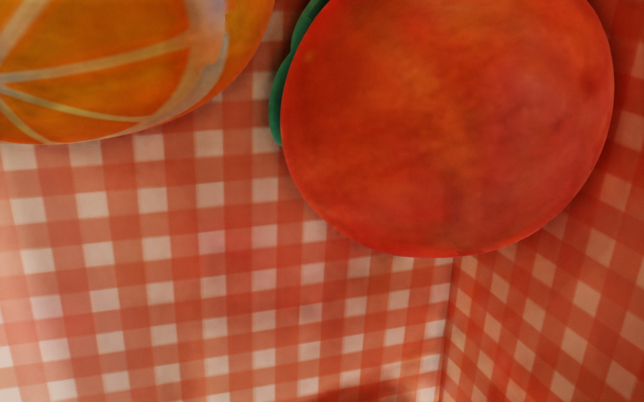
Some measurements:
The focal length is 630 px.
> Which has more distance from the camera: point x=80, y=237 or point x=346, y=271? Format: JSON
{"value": "point x=346, y=271"}
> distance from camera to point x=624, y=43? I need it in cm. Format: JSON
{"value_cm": 9.4}
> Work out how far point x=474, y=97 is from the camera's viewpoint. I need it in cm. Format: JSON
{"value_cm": 7.6}
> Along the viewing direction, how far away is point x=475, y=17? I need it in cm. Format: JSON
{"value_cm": 7.8}
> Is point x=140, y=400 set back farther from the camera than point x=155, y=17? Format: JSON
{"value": true}
